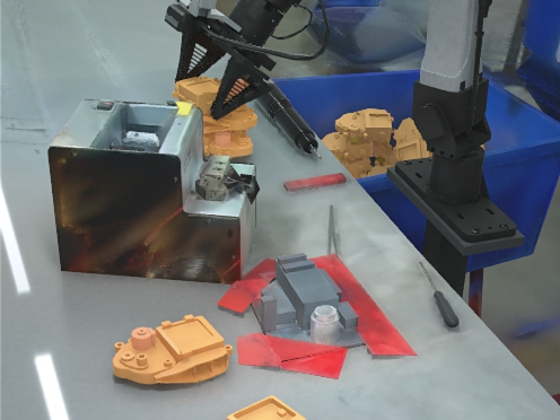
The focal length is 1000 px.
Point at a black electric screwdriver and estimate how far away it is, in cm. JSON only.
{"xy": [268, 102], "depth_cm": 139.7}
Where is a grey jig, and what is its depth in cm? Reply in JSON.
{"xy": [297, 299], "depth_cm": 97.0}
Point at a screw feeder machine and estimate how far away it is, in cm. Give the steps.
Pixel: (145, 215)
Endpoints: (50, 180), (256, 197)
Size in pixels = √((256 - 50)² + (197 - 180)²) = 207 px
True size ≈ 20.3 cm
Distance = focal length · true size / size in pixels = 1000 · 20.3 / 207 = 98.1 cm
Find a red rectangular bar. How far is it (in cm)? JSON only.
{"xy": [325, 181], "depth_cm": 124.7}
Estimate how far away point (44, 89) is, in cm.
145.0
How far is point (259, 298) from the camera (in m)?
1.013
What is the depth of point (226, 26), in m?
1.244
